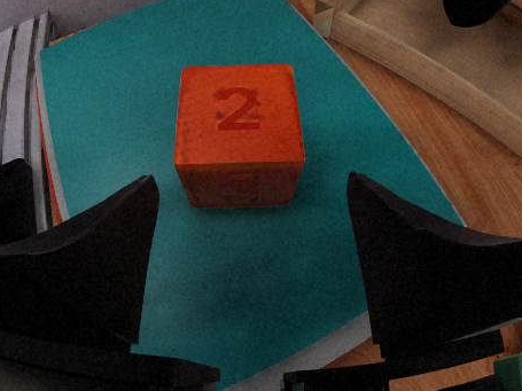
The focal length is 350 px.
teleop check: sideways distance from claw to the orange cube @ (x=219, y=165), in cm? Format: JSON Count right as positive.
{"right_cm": -1.5}
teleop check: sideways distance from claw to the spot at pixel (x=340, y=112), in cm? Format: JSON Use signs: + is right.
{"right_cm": 6.5}
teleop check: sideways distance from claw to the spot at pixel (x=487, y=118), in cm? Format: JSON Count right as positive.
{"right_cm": 20.1}
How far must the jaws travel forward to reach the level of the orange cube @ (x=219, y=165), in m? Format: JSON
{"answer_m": 0.009}
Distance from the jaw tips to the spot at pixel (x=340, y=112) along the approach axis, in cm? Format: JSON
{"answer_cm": 9.1}
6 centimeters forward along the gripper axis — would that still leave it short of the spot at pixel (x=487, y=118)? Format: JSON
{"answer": true}
